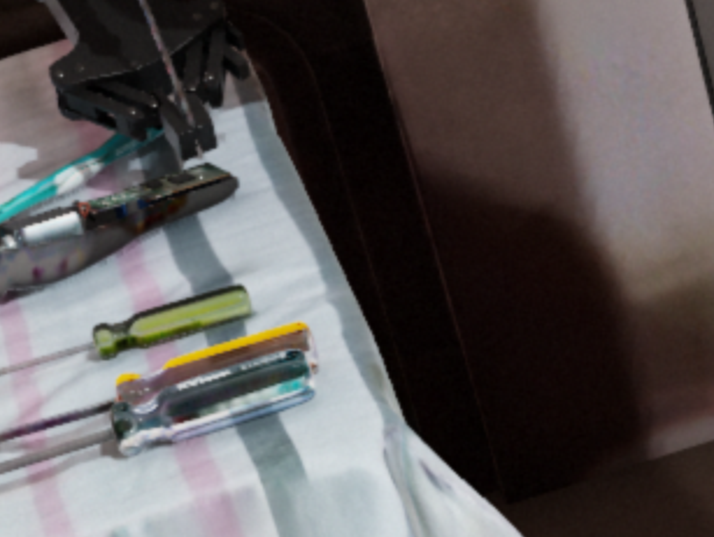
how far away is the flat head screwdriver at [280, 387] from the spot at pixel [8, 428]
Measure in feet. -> 0.4 ft
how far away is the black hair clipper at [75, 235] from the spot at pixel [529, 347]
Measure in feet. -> 4.0 ft
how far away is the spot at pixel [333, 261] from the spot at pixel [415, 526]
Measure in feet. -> 0.7 ft
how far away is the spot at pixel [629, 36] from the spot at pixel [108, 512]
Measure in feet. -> 4.6 ft
